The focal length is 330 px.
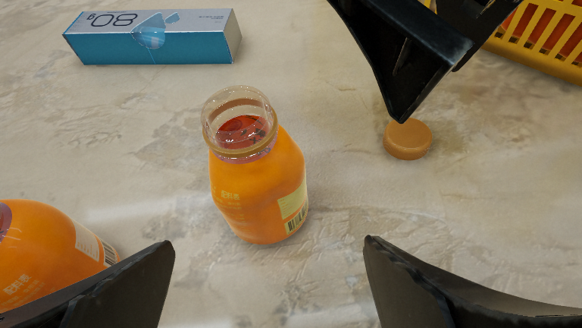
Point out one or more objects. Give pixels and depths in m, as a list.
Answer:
- yellow plastic basket (546, 64): 0.315 m
- orange bottle (251, 168): 0.177 m

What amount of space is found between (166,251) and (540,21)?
1.186ft

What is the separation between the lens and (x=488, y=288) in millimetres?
81

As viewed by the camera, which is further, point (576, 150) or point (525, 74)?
point (525, 74)

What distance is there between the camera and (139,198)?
279 millimetres

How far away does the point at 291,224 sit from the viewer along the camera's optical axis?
0.230m

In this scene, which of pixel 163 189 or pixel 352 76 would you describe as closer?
pixel 163 189

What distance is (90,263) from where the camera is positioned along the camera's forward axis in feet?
0.671

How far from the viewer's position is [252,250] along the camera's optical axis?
0.243 metres

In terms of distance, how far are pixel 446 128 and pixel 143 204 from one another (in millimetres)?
273

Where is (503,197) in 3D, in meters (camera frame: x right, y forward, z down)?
(0.163, 0.250, 0.026)

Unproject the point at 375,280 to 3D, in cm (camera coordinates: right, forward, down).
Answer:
(3.4, 13.0, 4.6)

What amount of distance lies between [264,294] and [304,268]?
0.107ft

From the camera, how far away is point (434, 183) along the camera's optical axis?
0.263m

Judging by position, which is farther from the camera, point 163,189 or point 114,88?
point 114,88

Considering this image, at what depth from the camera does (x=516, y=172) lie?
26.2 centimetres

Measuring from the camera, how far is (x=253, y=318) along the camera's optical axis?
216 mm

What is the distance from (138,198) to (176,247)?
62mm
